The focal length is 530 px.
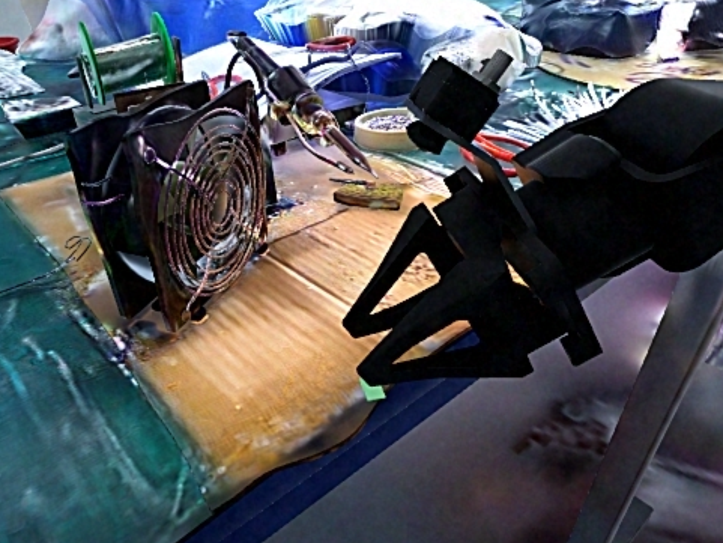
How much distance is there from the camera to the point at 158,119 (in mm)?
322

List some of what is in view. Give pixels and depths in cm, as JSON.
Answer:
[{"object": "white plastic bag", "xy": [329, 11], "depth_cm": 80.8}, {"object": "black fan", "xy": [170, 211], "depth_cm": 31.6}, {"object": "soldering iron", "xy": [295, 103], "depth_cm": 37.1}]

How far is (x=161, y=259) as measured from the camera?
0.980ft

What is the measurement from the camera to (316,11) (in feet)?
2.686

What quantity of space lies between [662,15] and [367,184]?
2.520ft

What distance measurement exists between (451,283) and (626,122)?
0.372ft

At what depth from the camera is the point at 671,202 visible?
0.754 ft

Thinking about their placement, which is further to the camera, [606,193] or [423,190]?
[423,190]

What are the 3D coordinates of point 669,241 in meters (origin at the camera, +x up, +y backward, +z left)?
(0.013, -0.245, -0.131)

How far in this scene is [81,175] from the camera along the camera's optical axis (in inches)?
10.98

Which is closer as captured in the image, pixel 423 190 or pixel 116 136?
pixel 116 136

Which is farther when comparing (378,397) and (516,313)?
(378,397)

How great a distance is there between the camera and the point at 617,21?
0.913m

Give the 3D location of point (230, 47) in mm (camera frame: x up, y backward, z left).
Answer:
(352, -825, 211)

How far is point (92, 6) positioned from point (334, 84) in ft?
2.009

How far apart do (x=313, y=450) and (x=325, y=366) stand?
6.0 centimetres

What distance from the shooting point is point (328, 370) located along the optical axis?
30.8cm

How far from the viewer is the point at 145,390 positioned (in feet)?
0.957
